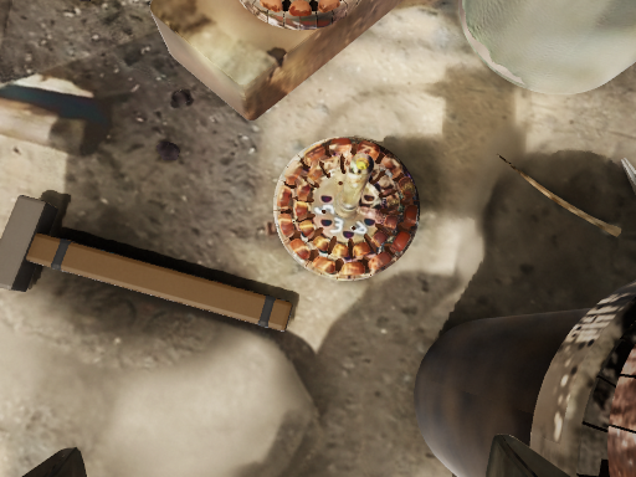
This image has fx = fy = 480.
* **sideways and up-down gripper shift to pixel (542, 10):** Right by 20.1 cm, then up by 10.2 cm
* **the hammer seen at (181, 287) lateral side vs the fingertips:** Left
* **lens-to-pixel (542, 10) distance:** 38.1 cm
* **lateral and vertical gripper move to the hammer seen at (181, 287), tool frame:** Left by 9.4 cm, then down by 11.5 cm
